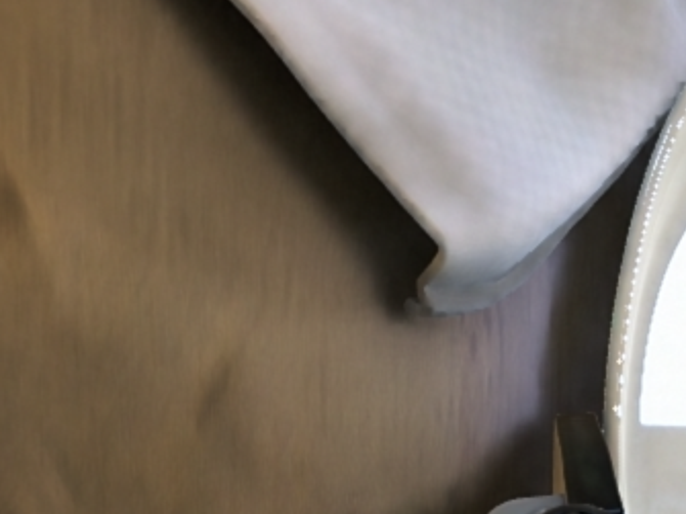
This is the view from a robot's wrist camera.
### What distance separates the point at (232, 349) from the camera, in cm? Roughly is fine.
12 centimeters

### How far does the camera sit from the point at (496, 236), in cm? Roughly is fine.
13 centimeters

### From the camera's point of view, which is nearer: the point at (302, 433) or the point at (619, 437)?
the point at (302, 433)

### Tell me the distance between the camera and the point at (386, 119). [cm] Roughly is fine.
12 centimeters

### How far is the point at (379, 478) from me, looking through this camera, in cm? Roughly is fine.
14 centimeters

